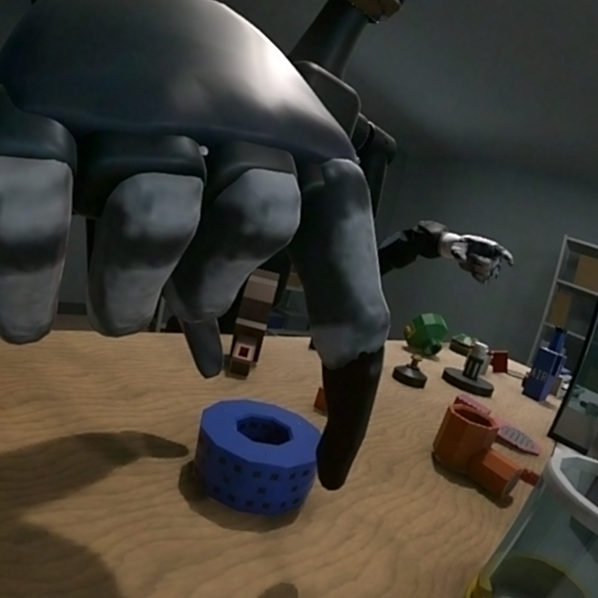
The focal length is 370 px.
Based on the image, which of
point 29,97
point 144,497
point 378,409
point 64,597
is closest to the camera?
point 29,97

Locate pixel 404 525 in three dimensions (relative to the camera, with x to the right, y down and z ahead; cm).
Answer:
(4.3, 8.9, 12.1)

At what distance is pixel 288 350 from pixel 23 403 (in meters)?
0.240

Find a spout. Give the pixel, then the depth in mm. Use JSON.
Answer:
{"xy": [472, 433], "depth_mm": 170}

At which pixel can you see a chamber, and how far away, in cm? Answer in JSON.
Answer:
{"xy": [569, 563], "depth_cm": 5.2}

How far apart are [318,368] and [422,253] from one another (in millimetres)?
584

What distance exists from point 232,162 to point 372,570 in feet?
0.396

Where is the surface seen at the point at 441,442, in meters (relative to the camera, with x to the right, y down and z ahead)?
(0.080, 0.078, 0.183)

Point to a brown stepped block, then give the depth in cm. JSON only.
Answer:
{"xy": [259, 282], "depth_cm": 27.4}

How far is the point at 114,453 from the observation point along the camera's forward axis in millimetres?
121

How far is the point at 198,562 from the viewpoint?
3.26 inches

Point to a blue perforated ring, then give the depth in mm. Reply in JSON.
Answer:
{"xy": [247, 470], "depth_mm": 108}

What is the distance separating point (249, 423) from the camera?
0.141m

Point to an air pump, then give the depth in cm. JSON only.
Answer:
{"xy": [541, 383], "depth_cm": 40.4}

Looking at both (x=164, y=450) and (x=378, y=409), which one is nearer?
(x=164, y=450)

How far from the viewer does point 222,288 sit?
0.073 meters

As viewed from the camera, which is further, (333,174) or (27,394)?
(27,394)

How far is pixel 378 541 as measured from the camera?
0.360ft

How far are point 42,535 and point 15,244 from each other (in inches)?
3.47

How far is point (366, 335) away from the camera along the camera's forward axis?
7.0 cm

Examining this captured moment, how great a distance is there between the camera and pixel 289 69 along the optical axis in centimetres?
7.9

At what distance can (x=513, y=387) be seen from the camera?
456 mm
